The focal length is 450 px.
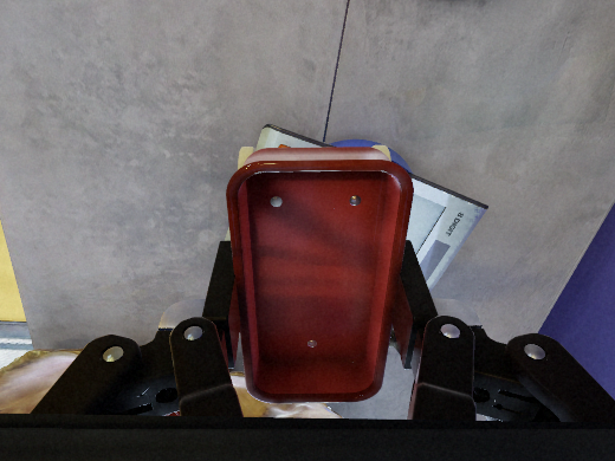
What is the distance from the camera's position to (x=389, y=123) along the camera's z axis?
29.2cm

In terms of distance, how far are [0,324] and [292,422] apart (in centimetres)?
166.9

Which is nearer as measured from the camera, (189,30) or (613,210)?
(189,30)

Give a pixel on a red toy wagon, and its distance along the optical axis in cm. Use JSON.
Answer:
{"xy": [323, 251], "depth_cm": 15.0}

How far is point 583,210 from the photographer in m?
0.339

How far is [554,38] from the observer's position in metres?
0.269

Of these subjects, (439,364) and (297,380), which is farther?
(297,380)

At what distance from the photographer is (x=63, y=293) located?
1.169ft

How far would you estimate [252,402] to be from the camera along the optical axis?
0.377 meters

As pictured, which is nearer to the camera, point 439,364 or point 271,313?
point 439,364

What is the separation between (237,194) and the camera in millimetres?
118

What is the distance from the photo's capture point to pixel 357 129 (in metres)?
0.293

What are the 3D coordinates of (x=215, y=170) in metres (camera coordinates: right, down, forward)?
(-0.063, -0.041, 0.304)

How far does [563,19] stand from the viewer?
0.863 feet

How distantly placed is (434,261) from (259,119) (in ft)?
0.481

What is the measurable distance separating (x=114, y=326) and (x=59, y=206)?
4.73 inches

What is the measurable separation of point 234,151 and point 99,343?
206 mm

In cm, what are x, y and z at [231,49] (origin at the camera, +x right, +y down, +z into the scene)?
(-4.5, -10.7, 26.1)
